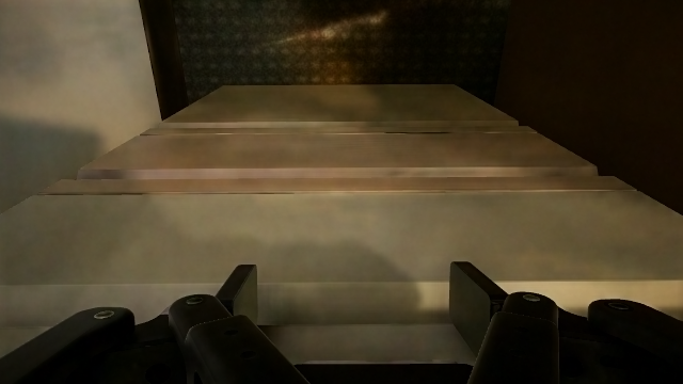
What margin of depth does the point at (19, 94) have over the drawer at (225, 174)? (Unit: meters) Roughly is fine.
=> 0.08 m.
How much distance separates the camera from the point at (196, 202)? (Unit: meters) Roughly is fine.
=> 0.24 m.
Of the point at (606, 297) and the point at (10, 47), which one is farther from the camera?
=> The point at (10, 47).
